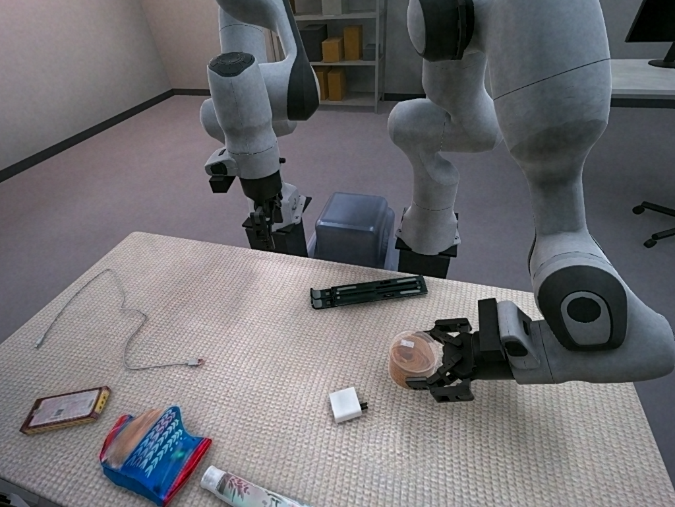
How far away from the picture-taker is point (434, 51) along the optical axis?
1.366ft

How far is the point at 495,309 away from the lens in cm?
47.0

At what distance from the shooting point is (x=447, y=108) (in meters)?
0.621

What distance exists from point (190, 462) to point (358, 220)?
71.3cm

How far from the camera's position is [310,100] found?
0.571m

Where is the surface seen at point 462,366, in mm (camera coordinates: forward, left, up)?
(505, -195, -175)

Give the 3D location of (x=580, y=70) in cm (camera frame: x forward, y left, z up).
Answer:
(31.3, -23.4, 17.6)

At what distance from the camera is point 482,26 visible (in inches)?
14.62

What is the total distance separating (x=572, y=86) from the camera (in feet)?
1.040

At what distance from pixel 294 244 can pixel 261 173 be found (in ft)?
1.856

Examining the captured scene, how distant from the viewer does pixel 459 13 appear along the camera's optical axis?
0.369 meters

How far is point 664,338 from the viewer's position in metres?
0.373

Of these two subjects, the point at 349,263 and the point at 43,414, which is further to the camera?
the point at 349,263

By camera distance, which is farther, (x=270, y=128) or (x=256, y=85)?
(x=270, y=128)

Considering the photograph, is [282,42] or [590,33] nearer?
[590,33]

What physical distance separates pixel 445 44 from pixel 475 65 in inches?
7.11

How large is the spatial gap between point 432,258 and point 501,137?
13.89 inches

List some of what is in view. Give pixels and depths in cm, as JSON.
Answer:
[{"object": "black folded laptop stand", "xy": [399, 290], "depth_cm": 80.4}, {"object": "grey usb cable", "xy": [39, 340], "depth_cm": 76.5}, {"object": "white power adapter", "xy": [347, 405], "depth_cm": 59.2}]
